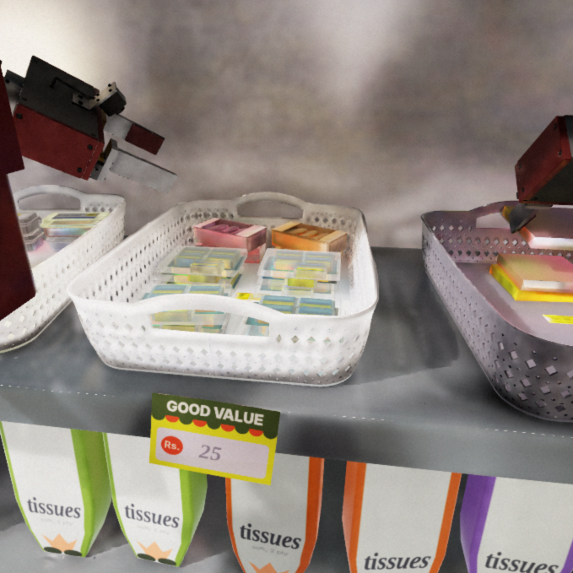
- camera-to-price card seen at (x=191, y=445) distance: 0.342 meters.
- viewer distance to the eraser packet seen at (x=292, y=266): 0.487 meters.
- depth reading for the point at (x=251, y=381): 0.359 meters.
